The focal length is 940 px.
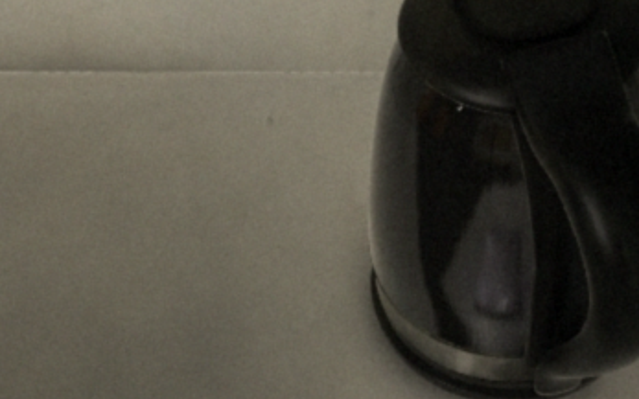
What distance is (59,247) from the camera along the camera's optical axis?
26.25 inches

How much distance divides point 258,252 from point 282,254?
17 mm

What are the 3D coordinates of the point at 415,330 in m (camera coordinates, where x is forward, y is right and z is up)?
(0.539, 0.055, -0.075)

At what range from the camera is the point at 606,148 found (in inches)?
14.64

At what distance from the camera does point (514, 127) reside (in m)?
0.402

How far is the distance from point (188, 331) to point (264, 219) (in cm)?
10.0

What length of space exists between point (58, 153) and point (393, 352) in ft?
1.031

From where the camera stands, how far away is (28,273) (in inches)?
25.79

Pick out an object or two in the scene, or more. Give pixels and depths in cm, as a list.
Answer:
- kettle (512, 258): 45.4 cm

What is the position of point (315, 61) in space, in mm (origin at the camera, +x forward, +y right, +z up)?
(740, -3, 108)

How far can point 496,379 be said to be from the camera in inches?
21.26

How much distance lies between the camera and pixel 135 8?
718 mm

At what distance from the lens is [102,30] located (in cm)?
74.1

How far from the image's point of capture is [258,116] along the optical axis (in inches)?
28.59
